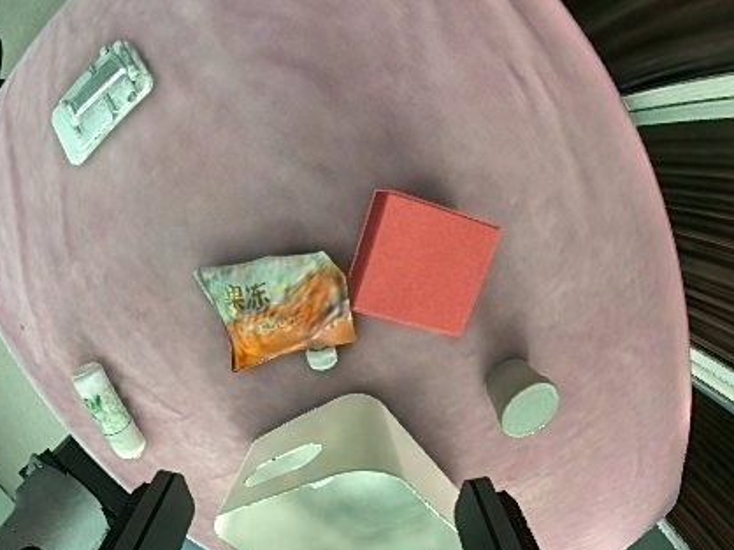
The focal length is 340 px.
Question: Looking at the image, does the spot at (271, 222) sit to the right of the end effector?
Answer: No

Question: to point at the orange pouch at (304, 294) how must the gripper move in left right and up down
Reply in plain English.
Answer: The horizontal and vertical correction to target the orange pouch at (304, 294) is 1.9cm left and 1.6cm up.

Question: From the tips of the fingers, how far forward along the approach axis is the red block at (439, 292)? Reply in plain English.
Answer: The fingertips would draw even with the red block at (439, 292) after a forward move of 10.6cm.

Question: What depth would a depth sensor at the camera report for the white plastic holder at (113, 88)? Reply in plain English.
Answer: The distance between the lens and the white plastic holder at (113, 88) is 21.7cm.

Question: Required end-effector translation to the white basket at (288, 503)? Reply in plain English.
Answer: Relative to the gripper's fingertips, the white basket at (288, 503) is positioned 4.7cm left, 21.7cm down and 15.1cm forward.

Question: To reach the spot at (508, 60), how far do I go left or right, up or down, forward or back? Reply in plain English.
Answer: In gripper coordinates, the offset from the fingertips to the spot at (508, 60) is 14.3cm right, 19.9cm up and 17.9cm forward.

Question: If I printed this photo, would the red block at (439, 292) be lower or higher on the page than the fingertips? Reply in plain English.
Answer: In the photo, the red block at (439, 292) appears higher than the fingertips.

